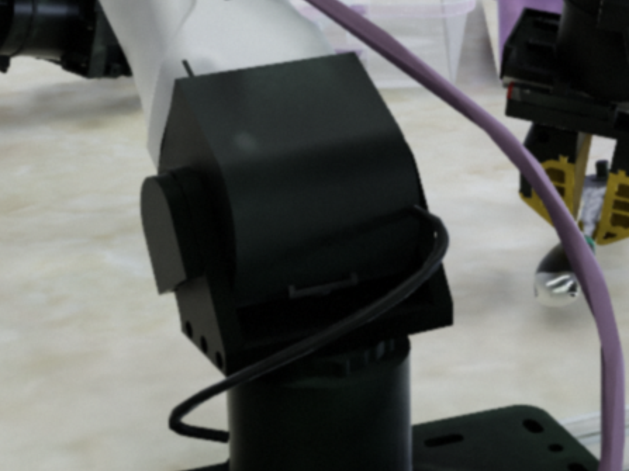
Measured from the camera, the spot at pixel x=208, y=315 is 52.6 cm away.
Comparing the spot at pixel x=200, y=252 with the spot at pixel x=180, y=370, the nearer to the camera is the spot at pixel x=200, y=252.
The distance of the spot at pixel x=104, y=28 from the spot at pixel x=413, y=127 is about 19.7 cm.
